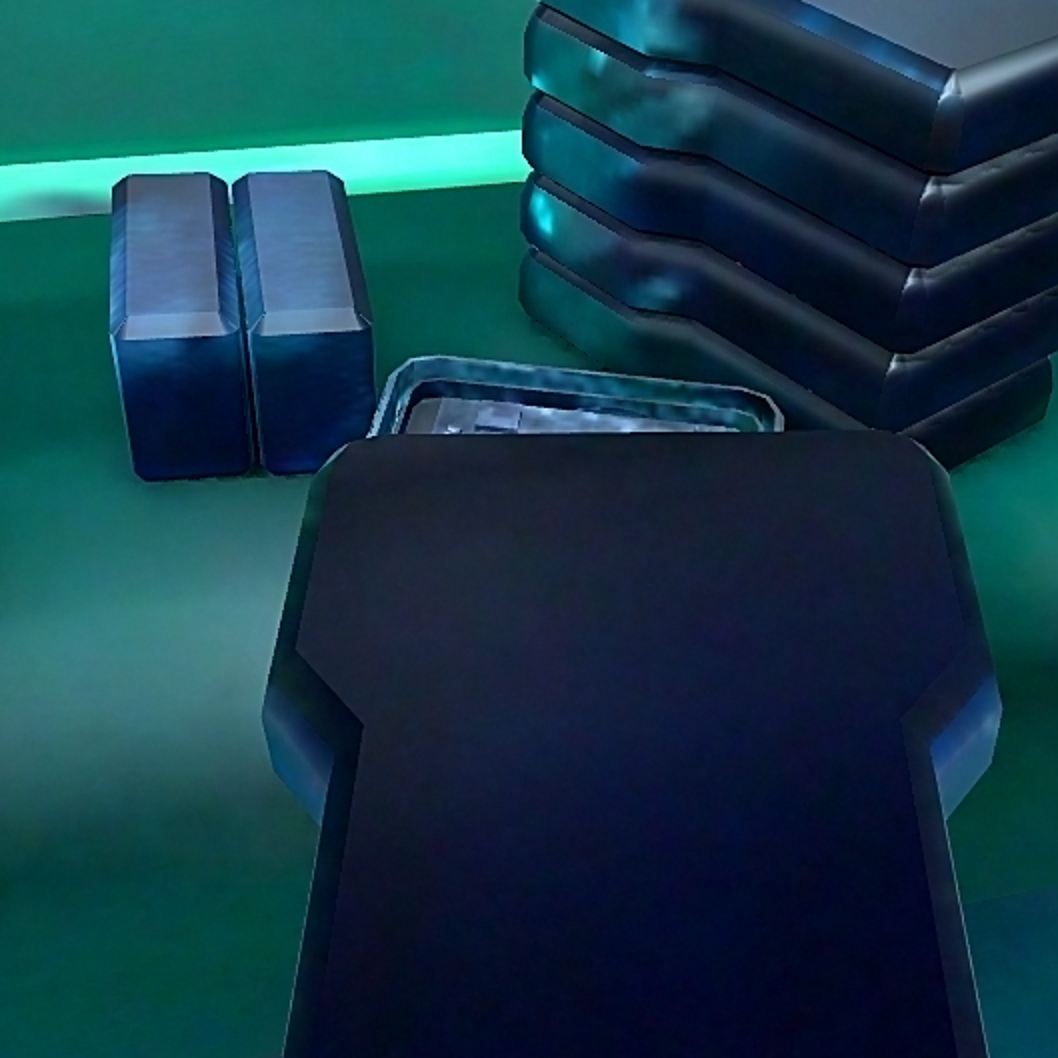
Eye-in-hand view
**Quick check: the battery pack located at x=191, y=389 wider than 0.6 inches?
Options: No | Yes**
Yes

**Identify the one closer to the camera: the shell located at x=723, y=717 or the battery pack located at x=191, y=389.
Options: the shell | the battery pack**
the shell

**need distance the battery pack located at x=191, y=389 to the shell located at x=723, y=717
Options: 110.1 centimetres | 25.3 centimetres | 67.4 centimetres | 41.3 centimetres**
25.3 centimetres

